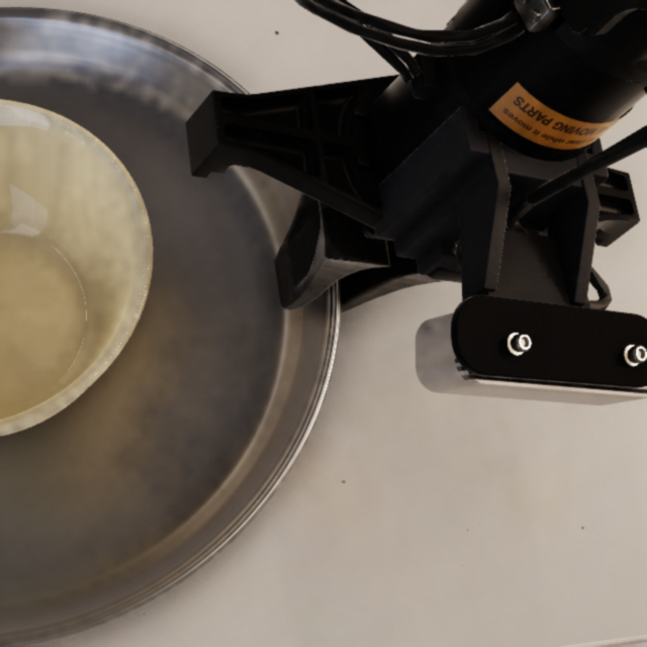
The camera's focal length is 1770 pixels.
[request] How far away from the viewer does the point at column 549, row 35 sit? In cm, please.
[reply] 49.1
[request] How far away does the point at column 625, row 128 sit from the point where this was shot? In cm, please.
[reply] 68.3
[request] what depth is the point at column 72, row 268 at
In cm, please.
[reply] 64.8
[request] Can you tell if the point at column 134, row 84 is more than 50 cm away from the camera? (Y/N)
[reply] Y
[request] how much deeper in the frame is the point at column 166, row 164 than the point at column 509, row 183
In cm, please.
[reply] 16.0
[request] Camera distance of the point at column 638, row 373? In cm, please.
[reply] 53.7
